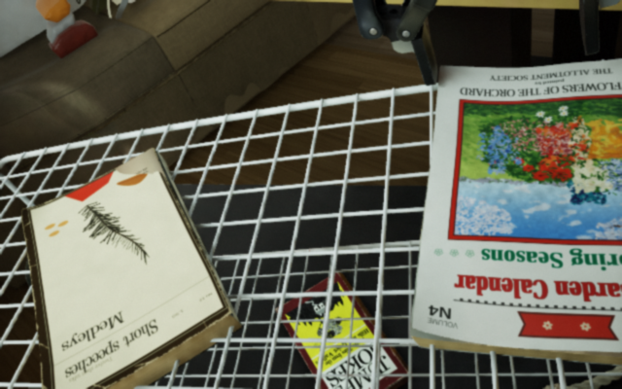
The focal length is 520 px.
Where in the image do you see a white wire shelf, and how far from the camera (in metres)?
(287, 109), 0.394 metres

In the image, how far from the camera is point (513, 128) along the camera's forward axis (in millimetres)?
305

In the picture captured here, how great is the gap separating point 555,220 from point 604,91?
98 millimetres

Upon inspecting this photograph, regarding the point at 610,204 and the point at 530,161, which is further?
the point at 530,161

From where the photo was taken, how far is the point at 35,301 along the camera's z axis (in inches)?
12.62

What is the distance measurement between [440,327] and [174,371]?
0.14 metres

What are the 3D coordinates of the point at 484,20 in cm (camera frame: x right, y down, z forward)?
(27.2, -27.2, 81.4)

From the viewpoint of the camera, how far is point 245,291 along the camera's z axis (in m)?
0.78

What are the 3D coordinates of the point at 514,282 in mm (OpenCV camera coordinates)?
(95, 41, 243)

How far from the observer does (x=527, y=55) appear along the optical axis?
87.3cm

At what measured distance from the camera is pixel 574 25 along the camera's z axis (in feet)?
4.23

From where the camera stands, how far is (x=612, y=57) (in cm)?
128.4

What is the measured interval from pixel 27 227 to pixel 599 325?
358 mm

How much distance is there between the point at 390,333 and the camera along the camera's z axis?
26.22 inches

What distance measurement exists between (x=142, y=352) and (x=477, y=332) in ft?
0.56

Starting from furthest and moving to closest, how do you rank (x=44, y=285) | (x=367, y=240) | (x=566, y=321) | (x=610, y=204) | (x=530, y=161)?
(x=367, y=240), (x=44, y=285), (x=530, y=161), (x=610, y=204), (x=566, y=321)

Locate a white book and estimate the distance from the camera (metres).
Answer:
(124, 306), 0.299 metres

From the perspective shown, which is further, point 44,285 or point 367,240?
point 367,240

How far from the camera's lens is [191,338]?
0.27m
